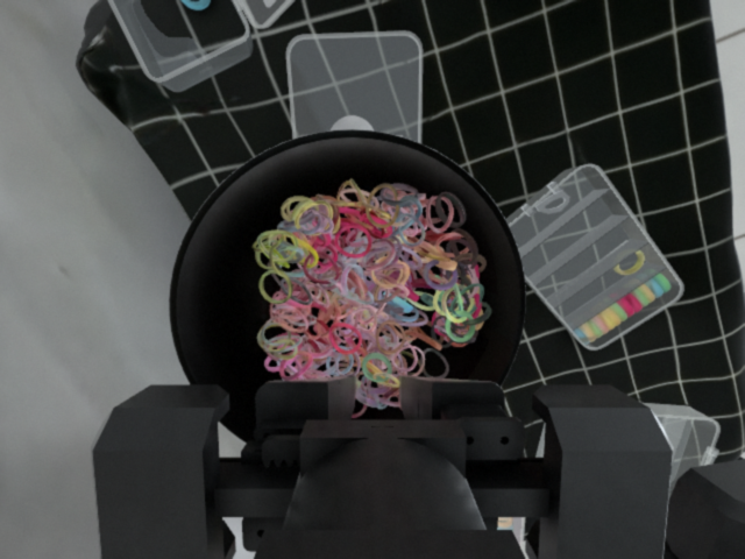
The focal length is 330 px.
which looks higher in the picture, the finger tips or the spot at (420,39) the spot at (420,39)
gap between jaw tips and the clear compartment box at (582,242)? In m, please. 0.170
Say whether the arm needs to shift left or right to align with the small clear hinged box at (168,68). left
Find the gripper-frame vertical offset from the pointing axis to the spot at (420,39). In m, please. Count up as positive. +0.209
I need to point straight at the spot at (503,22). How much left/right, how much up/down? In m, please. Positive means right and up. +0.077, +0.218
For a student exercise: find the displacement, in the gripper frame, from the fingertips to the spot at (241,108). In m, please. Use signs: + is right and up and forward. -0.086, +0.169, +0.023
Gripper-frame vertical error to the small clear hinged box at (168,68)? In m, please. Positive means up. +0.187
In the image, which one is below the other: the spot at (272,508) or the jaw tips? the spot at (272,508)
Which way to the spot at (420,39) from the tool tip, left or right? right
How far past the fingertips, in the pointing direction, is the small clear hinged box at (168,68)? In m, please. 0.010
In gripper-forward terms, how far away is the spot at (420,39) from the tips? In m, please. 0.020
